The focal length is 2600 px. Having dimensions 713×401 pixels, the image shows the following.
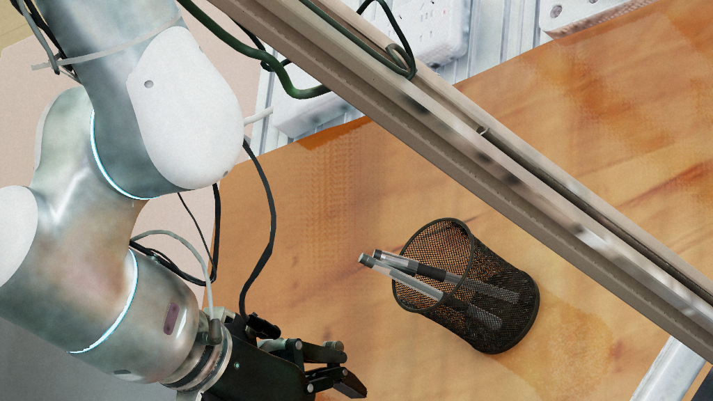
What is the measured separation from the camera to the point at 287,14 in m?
1.327

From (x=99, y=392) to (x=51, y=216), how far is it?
18.81 inches

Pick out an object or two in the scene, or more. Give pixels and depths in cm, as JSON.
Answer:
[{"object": "black pen holder", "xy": [516, 313], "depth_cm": 231.9}]

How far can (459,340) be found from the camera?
2.356m

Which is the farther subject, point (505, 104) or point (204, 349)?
point (505, 104)

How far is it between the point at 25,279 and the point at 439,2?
68.4 centimetres

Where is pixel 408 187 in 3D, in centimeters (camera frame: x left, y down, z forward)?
(-5.0, -1.2, 250.3)

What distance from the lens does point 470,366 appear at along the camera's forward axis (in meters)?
2.330

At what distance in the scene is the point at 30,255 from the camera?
6.608 feet

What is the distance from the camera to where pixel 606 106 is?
2.366 meters

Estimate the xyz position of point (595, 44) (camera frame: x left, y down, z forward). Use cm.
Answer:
(-22.2, -14.5, 241.5)

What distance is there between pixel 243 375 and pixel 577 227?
0.764m

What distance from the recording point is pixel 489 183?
1449mm

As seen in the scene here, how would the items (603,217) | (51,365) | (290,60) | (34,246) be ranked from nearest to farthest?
1. (290,60)
2. (603,217)
3. (34,246)
4. (51,365)

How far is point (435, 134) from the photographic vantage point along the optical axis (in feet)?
4.655

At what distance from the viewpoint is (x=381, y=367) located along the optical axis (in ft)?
7.906

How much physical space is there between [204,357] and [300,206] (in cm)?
47.5

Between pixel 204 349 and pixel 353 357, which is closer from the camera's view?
pixel 204 349
